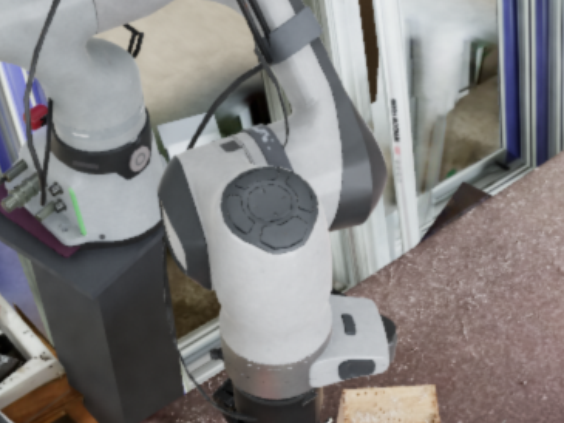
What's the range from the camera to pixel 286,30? I'd estimate 89 centimeters.
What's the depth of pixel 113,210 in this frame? About 142 centimeters from the camera.
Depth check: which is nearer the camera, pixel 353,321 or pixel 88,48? Pixel 353,321, by the look of it.
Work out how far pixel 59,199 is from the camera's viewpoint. Approximately 145 centimeters.
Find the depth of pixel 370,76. 281 centimeters.
